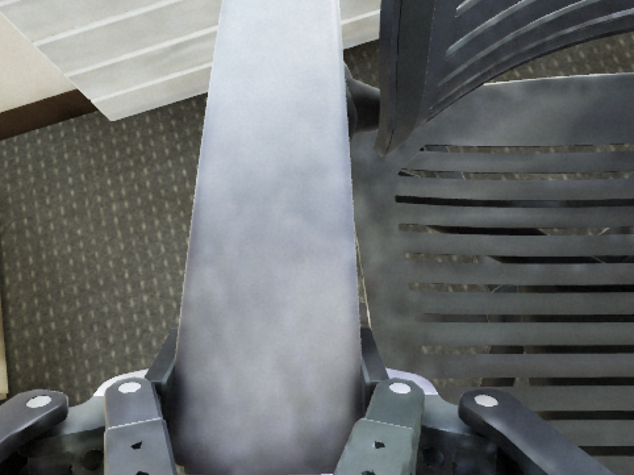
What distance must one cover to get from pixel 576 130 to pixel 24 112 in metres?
0.935

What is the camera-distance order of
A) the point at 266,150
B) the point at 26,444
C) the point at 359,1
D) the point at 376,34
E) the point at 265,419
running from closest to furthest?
the point at 26,444 → the point at 265,419 → the point at 266,150 → the point at 359,1 → the point at 376,34

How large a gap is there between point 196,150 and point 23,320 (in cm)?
45.2

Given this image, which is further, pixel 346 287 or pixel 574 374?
pixel 574 374

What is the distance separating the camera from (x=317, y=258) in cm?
14.9

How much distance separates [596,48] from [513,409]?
105.1 centimetres

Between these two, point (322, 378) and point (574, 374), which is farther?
point (574, 374)

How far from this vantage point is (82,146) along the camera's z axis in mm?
981

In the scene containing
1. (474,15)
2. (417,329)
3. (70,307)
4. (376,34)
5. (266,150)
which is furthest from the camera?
(70,307)

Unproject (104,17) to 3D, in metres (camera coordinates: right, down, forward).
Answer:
(-0.263, -0.272, 0.602)

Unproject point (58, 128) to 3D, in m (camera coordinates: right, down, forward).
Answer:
(-0.528, -0.223, 0.993)

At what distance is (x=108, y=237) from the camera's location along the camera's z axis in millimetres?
935

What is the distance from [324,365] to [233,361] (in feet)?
0.080

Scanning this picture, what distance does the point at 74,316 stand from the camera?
90.5 cm

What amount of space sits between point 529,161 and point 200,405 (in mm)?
422

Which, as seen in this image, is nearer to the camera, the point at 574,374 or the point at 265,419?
the point at 265,419

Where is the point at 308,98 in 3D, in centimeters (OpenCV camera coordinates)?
(-0.3, -4.9, 17.6)

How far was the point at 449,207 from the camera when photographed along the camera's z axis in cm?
45.2

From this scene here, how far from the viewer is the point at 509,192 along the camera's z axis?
463 millimetres

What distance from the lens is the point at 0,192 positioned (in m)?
0.969

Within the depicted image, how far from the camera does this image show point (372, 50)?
99.0 cm

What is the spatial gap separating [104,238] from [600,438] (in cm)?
83.1

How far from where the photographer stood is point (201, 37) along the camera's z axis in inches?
27.16
